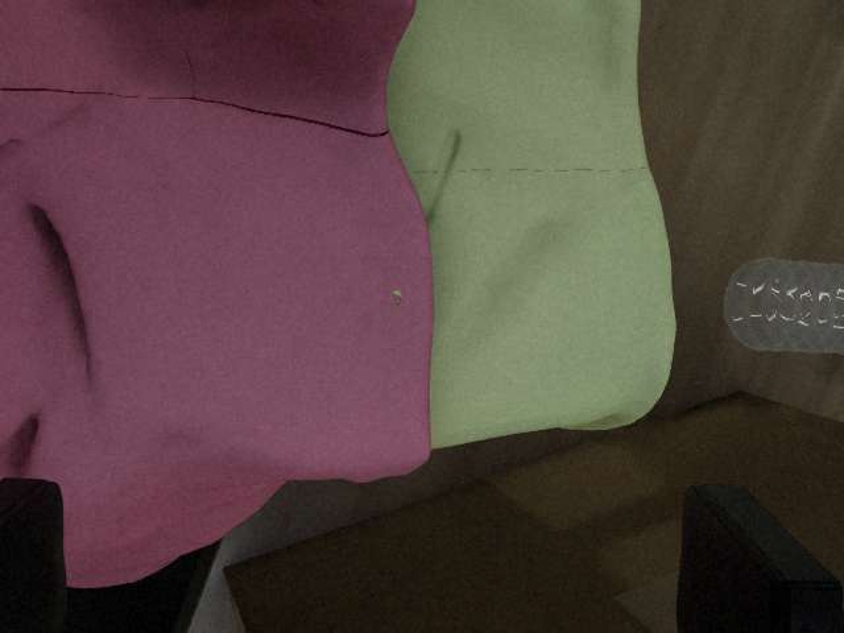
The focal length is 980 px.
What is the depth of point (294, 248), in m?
0.193
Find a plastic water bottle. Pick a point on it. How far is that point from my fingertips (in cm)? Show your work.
Where the fingertips would meet: at (370, 532), depth ≈ 13.9 cm
Plastic water bottle: at (772, 292), depth ≈ 59.5 cm
Forward = object depth - fingertip depth = 59.5 - 13.9 = 45.6 cm
Right of the fingertips ≈ 21.9 cm
Down from the fingertips ≈ -4.5 cm
Straight-line distance = √(forward² + right² + down²) = √(45.6² + 21.9² + (-4.5)²) = 50.8 cm
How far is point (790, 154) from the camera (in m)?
0.648
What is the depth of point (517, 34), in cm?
21.7
